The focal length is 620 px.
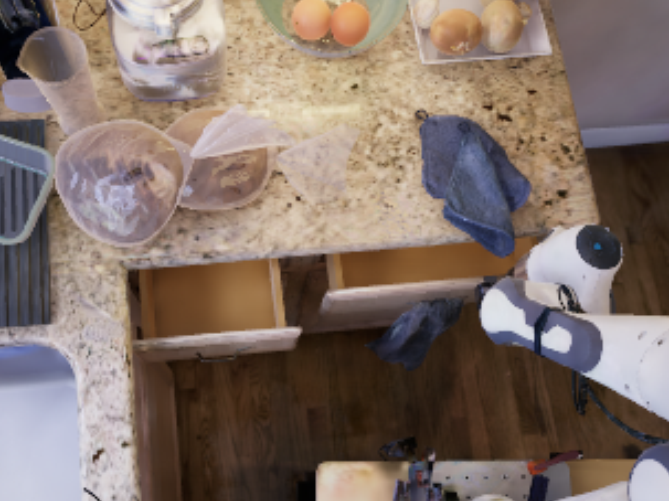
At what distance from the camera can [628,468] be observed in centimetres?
126.5

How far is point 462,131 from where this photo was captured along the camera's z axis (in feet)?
4.084

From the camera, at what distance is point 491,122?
1308 millimetres

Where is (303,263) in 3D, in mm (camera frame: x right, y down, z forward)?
(-71, 37, 1337)

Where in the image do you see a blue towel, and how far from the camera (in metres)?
(478, 217), 1.194 metres

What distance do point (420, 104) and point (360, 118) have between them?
0.410 ft

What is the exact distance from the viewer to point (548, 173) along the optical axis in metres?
1.283

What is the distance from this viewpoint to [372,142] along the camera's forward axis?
125.7cm

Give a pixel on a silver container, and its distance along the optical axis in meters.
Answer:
(155,40), 1.122 meters

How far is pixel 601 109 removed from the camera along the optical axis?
2.212 metres

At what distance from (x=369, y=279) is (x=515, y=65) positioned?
0.523 metres

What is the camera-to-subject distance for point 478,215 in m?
1.198

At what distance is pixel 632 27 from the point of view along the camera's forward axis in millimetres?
1824

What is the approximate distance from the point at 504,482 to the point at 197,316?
699 millimetres

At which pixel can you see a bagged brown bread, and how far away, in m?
[93, 175], 1.040 m

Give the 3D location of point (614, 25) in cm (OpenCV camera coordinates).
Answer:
(73.2, -57.6, 180.3)

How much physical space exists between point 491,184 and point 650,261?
4.511 feet
